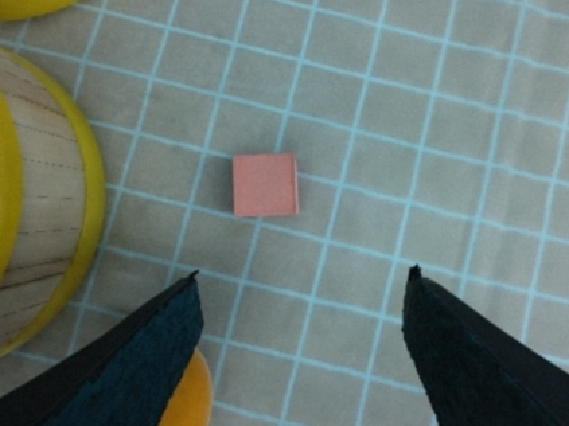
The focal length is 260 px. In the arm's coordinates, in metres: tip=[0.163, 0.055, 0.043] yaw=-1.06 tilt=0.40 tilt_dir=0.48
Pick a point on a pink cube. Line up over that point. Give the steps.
Pink cube: pixel (272, 174)
Spot straight below the gripper: (304, 253)
Gap right in the picture ≈ -0.017 m
Gap up in the picture ≈ 0.049 m
Picture right, in the arm's axes = (cos(yaw), sin(yaw)) = (cos(-1.06), sin(-1.06)) = (0.489, -0.872)
Picture up, in the arm's axes = (-sin(yaw), cos(yaw)) = (0.872, 0.489)
Move = gap right * picture right + gap up * picture up = -0.017 * (0.489, -0.872) + 0.049 * (0.872, 0.489) = (0.034, 0.039) m
New position = tip + move = (0.163, 0.055) + (0.034, 0.039) = (0.197, 0.094) m
Distance to move = sqrt(0.034^2 + 0.039^2) = 0.052 m
Lined up already (within 0.02 m)? 0.052 >= 0.02, so no
